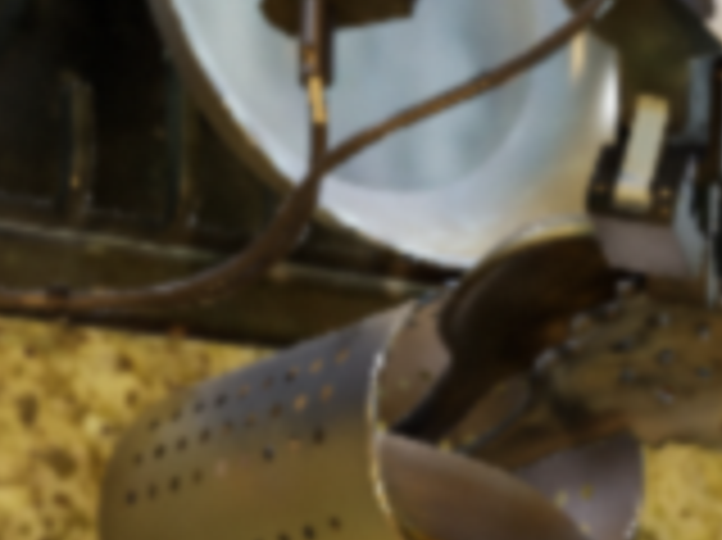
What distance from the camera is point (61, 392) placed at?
3.289 ft

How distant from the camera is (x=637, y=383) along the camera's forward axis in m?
0.92

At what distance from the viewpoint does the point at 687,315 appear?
895mm

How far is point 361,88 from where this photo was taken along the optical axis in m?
1.09

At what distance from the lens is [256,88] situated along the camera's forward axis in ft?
3.46

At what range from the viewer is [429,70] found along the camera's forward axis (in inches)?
43.79

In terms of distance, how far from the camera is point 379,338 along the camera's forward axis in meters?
0.88

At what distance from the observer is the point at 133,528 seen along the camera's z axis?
3.184 ft
